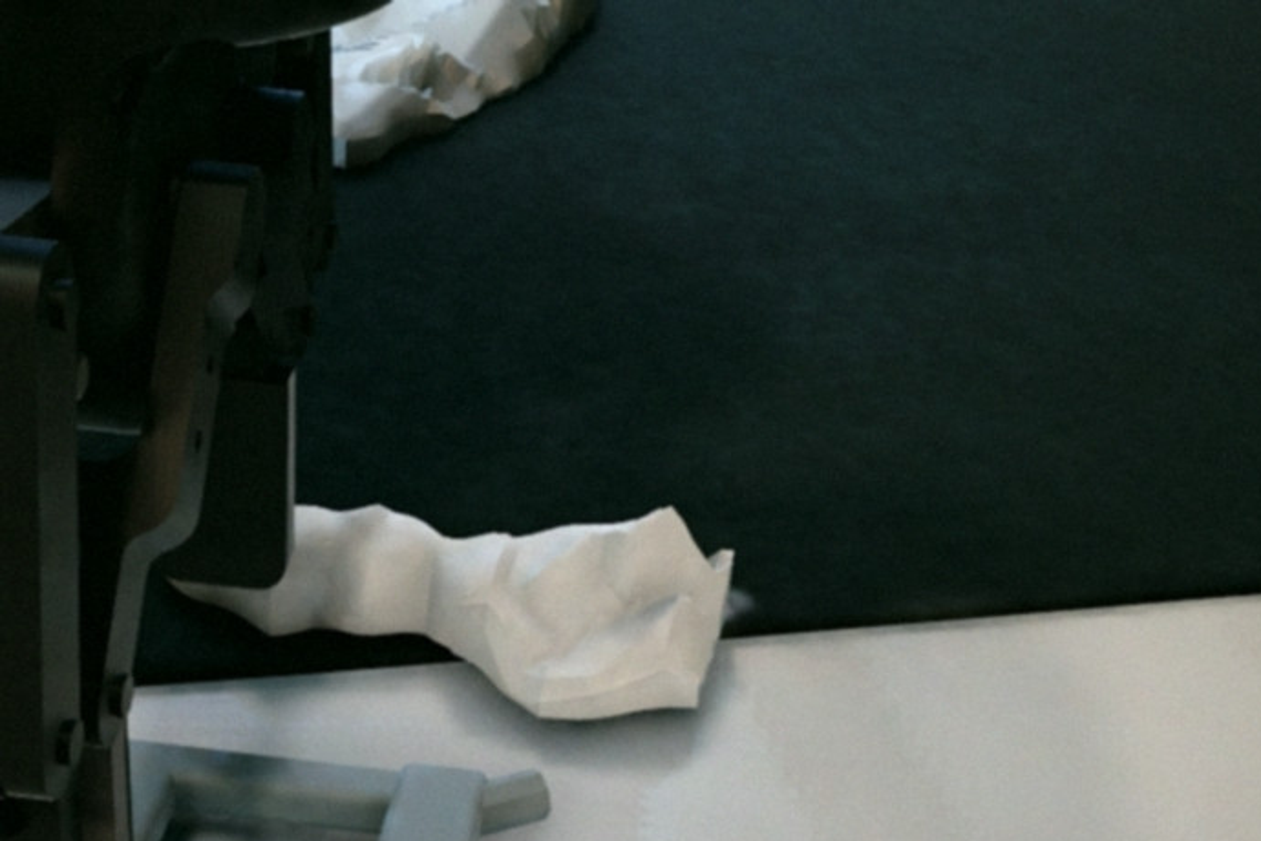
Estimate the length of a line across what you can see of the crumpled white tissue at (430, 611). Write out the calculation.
Actual span ≈ 8.9 cm
Edges: (228, 610), (725, 613)
Span in pixels = √((725 − 228)² + (613 − 610)²) = 497 px
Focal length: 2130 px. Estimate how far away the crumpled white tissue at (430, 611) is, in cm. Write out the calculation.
Distance from the camera = focal length × actual span ÷ span in pixels = 2130 × 8.9 ÷ 497 = 38.1 cm
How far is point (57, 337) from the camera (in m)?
0.204
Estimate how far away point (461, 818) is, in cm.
32.5
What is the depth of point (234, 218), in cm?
24.3
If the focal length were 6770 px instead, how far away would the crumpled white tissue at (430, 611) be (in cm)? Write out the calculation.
Distance from the camera = focal length × actual span ÷ span in pixels = 6770 × 8.9 ÷ 497 = 121.2 cm
